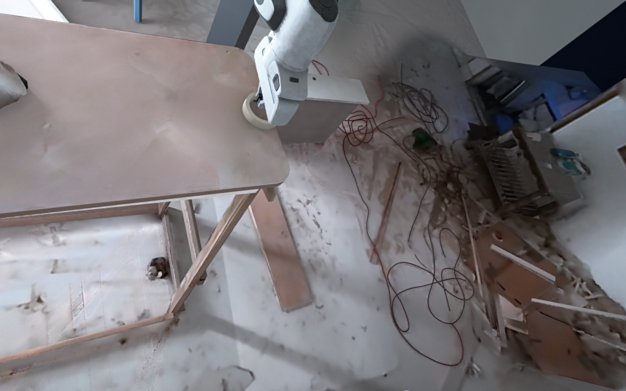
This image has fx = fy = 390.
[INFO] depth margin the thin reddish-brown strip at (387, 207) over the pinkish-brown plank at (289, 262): 22 in
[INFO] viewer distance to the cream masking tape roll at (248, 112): 35 in
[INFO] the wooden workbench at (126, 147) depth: 29 in
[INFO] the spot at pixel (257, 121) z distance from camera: 35 in
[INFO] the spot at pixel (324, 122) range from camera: 92 in
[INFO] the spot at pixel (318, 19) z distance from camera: 26 in
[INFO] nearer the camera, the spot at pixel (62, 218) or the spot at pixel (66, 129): The spot at pixel (66, 129)
